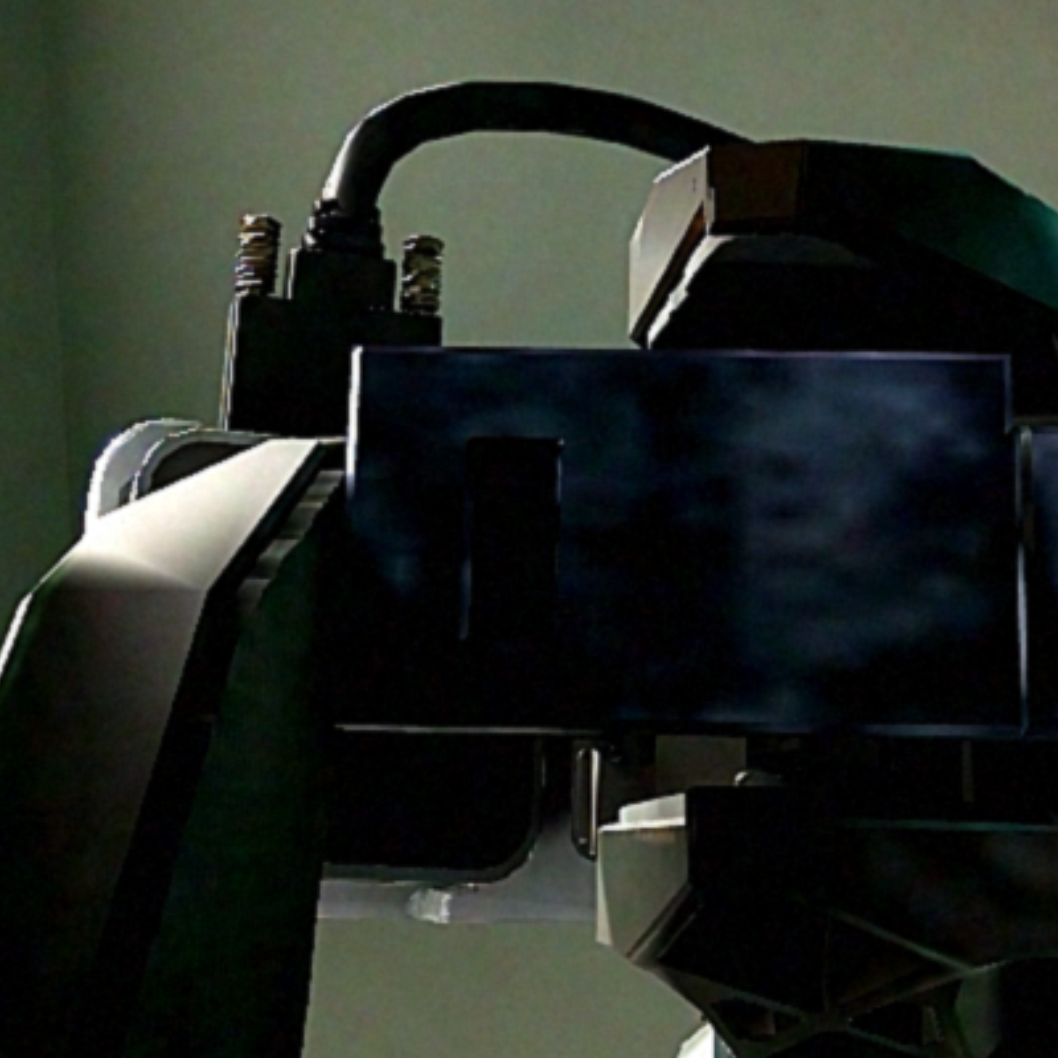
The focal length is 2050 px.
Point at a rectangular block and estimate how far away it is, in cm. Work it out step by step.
Position in the image: (937, 569)
Opposite edges: (766, 737), (773, 351)
Size in the image = √((773 - 766)² + (737 - 351)²) = 386 px
Real size ≈ 1.9 cm
Depth = focal length × real size / size in the image = 2050 × 1.9 / 386 = 10.1 cm
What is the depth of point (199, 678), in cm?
7.5
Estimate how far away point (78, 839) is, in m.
0.067
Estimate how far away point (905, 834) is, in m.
0.107
